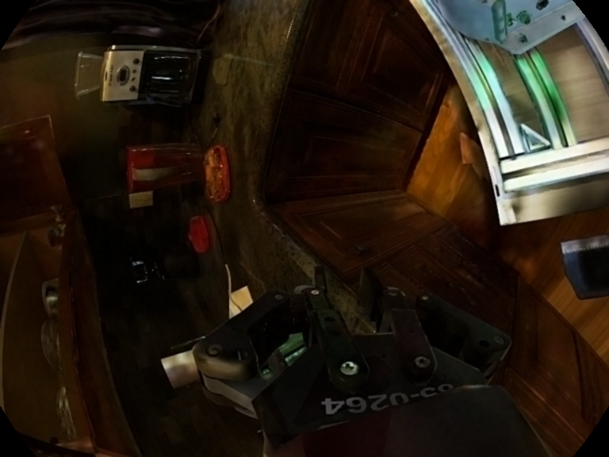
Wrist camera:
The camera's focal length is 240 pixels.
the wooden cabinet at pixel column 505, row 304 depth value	49.9 cm
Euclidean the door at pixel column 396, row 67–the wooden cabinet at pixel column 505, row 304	76.8 cm
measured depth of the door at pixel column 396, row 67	58.8 cm
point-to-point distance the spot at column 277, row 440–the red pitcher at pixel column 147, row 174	68.8 cm
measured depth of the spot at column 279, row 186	59.6 cm
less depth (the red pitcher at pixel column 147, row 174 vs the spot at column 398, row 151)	The red pitcher at pixel column 147, row 174
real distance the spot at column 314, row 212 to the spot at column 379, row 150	35.9 cm
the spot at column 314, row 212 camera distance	63.2 cm
